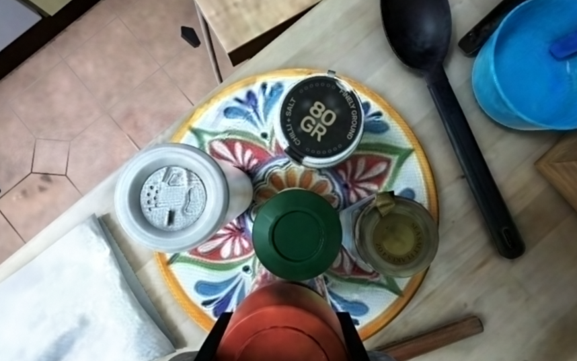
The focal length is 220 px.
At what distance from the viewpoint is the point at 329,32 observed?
8.94 inches

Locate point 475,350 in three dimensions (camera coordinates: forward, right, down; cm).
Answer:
(21.0, 18.1, 16.4)

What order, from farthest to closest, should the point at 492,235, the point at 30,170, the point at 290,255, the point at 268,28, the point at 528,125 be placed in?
the point at 30,170
the point at 268,28
the point at 492,235
the point at 528,125
the point at 290,255

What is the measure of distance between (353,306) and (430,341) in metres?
0.078

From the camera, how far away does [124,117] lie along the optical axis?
1.175 metres

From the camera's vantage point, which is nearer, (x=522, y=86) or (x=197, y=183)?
(x=197, y=183)

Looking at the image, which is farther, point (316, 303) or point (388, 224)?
point (388, 224)

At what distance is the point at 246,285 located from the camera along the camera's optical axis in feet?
0.685

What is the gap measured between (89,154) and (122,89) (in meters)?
0.377

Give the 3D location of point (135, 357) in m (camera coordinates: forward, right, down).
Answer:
(0.208, -0.140, 0.163)

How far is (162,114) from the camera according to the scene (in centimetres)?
117.2

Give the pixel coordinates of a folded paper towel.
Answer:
(83, 337)

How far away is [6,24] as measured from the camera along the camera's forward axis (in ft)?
3.346

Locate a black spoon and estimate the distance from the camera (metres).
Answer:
[419, 19], 0.218 metres

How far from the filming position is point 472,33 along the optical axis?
0.202 meters

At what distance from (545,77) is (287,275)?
0.320m

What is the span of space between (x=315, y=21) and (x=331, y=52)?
0.117 ft

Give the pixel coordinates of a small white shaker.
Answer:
[175, 188]

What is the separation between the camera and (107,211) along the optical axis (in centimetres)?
22.3

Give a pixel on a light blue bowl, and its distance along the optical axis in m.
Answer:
(514, 85), 0.216 m

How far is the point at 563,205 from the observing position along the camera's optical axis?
0.702ft
